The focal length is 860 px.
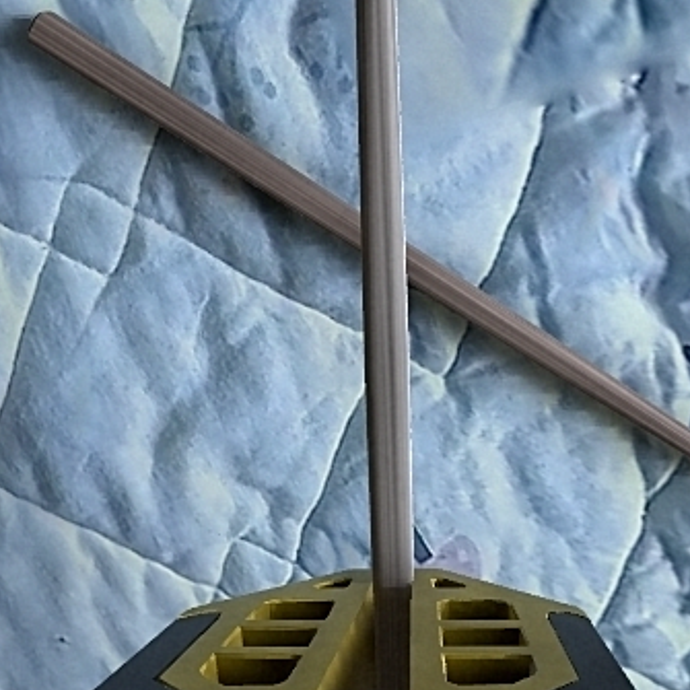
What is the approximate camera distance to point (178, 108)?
0.175 m

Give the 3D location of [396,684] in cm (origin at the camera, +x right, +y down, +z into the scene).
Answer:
(1.0, 5.8, 14.9)

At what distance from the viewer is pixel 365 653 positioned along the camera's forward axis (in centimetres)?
13.5

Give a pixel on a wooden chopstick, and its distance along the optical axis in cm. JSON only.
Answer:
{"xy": [472, 303], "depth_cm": 18.3}

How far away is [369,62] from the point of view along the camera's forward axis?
110mm

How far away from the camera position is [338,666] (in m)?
0.112

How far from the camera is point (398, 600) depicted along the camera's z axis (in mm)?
142

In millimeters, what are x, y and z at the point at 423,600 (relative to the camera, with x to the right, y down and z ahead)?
(13, 38, 131)

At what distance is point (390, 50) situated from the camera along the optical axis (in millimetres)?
110

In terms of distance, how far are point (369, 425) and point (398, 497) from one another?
0.013m

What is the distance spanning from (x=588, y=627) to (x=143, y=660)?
0.058 metres

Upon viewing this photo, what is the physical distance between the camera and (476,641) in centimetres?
11.9

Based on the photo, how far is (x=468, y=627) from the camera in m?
0.118

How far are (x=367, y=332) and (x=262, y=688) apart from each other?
0.049 metres
